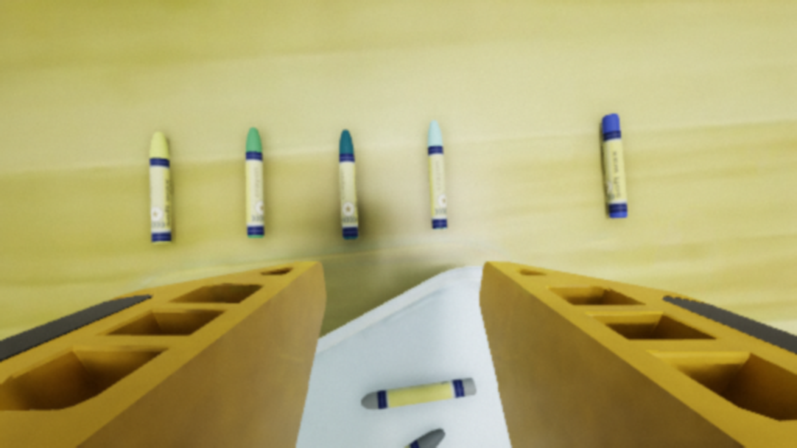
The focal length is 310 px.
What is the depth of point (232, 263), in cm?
20.6
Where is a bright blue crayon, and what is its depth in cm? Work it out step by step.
Pixel: (615, 147)
Edge pixels: (610, 113), (618, 217)
Apparent size = √((618 − 610)² + (217 − 113)²) = 104 px
Actual size ≈ 6.9 cm
Depth = focal length × actual size / apparent size = 310 × 6.9 / 104 = 20.6 cm
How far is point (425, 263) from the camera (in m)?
0.209
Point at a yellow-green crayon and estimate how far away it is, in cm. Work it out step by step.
Pixel: (156, 159)
Edge pixels: (158, 132), (161, 242)
Apparent size = √((161 − 158)² + (242 − 132)²) = 110 px
Actual size ≈ 7.1 cm
Depth = focal length × actual size / apparent size = 310 × 7.1 / 110 = 20.0 cm
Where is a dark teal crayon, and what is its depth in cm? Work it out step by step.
Pixel: (347, 185)
Edge pixels: (345, 129), (350, 239)
Apparent size = √((350 − 345)² + (239 − 129)²) = 110 px
Actual size ≈ 7.2 cm
Depth = focal length × actual size / apparent size = 310 × 7.2 / 110 = 20.3 cm
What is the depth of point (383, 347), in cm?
20.3
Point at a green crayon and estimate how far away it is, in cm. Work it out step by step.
Pixel: (256, 159)
Edge pixels: (255, 127), (255, 237)
Apparent size = 237 − 127 = 110 px
Actual size ≈ 7.2 cm
Depth = focal length × actual size / apparent size = 310 × 7.2 / 110 = 20.3 cm
